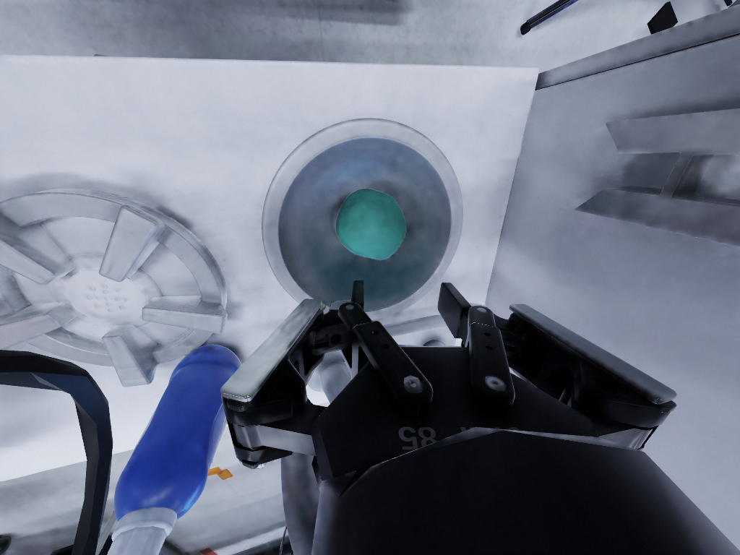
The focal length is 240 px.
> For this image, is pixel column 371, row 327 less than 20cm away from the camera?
yes
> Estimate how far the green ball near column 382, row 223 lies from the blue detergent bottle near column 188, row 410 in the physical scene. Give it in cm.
approx. 18.7cm
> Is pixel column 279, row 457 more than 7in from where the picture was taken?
no
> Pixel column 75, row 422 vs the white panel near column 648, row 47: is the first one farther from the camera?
yes
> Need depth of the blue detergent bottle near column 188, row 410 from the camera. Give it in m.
approx. 0.153m
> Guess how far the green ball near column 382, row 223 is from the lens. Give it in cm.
approx. 19.7cm
